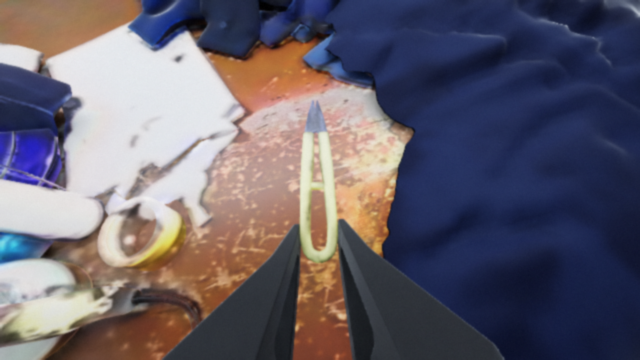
how far till the fingertips are even with the white bottle
(in mm) -> around 101 mm
To center the gripper on the yellowish tape roll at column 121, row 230, go left or right? -> left
Estimate the sideways and vertical offset of the surface at column 347, row 33 from the gripper's line of sight. (in mm) -> right: 52 mm / up: 117 mm
